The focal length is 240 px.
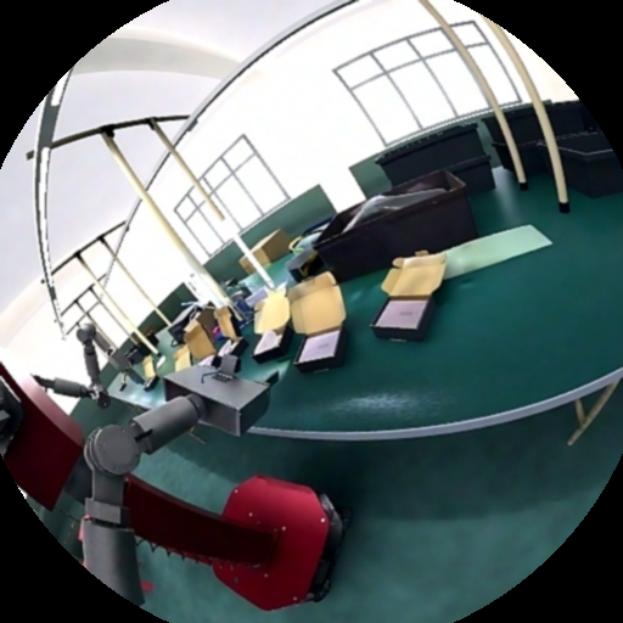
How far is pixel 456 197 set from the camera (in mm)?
445

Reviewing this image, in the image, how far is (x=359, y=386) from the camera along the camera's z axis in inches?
15.31

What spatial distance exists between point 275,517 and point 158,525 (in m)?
0.448

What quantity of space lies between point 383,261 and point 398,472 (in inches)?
34.25

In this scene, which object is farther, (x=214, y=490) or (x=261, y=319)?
(x=214, y=490)

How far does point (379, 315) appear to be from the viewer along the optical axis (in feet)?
1.492

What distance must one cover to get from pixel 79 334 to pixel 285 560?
1.044 m

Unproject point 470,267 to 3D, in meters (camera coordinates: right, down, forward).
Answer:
(0.345, -0.097, 0.427)

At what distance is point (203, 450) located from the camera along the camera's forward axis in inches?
62.23

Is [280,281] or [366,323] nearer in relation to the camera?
[366,323]

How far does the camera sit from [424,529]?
1.765ft

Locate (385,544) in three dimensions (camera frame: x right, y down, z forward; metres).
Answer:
(0.285, 0.903, 0.561)

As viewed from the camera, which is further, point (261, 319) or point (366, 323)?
point (261, 319)

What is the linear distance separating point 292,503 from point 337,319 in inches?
27.04

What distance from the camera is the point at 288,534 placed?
0.536 meters

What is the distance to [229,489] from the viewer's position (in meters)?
1.150

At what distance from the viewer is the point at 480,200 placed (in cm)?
63.5
